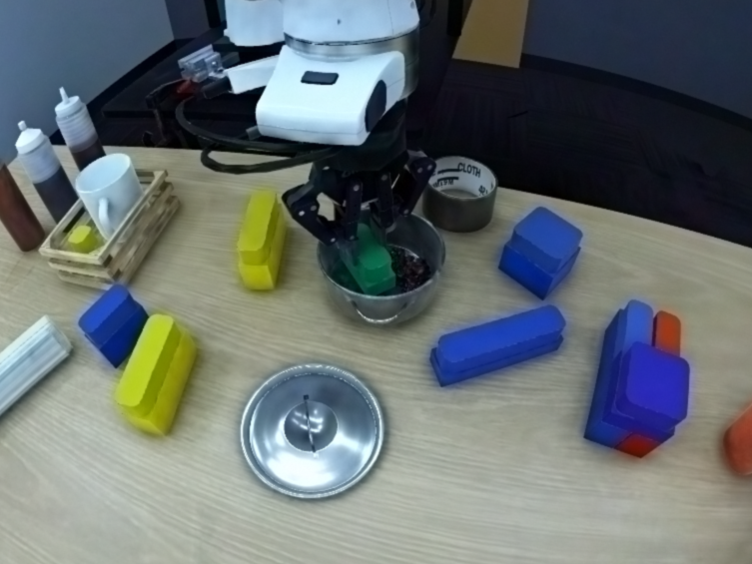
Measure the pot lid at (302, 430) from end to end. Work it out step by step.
Real span ~ 12.1 cm
Edges: (239, 430), (384, 430)
Span in pixels = 384 - 239 = 145 px
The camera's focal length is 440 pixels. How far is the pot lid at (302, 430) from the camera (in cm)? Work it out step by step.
Depth = focal length * real span / span in pixels = 440 * 12.1 / 145 = 36.7 cm
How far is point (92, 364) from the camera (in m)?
0.406
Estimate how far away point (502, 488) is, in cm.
32.0
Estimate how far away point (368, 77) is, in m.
0.228
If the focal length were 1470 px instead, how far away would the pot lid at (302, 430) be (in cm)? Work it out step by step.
Depth = focal length * real span / span in pixels = 1470 * 12.1 / 145 = 122.7 cm
